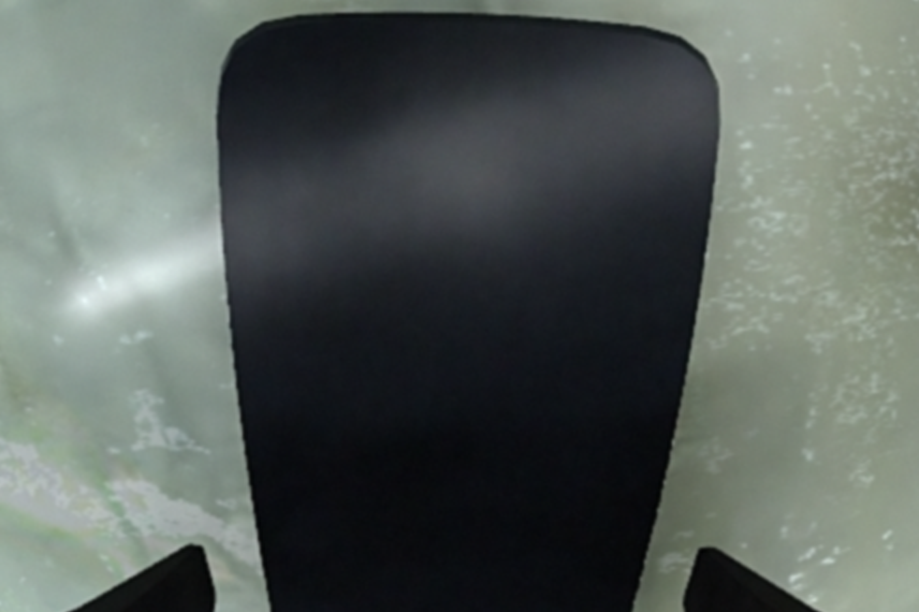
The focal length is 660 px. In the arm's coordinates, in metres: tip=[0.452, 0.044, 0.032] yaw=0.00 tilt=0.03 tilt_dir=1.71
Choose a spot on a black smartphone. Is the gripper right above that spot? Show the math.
Black smartphone: pixel (402, 434)
Going straight down, the gripper lands at: (447, 556)
Gap right in the image ≈ -0.008 m
Gap up in the image ≈ 0.026 m
Image right, in the arm's axes = (cos(yaw), sin(yaw)) = (cos(0.00), sin(0.00)) = (1.000, 0.000)
Image up, in the arm's axes = (-sin(yaw), cos(yaw)) = (0.000, 1.000)
Move = gap right × image right + gap up × image up = -0.008 × (1.000, 0.000) + 0.026 × (0.000, 1.000) = (-0.008, 0.026) m
Target = tip + move = (0.452, 0.044) + (-0.008, 0.026) = (0.444, 0.070) m
Length of the move = √((-0.008)² + 0.026²) = 0.027 m
Lined up (within 0.02 m)? 0.027 ≥ 0.02, so no
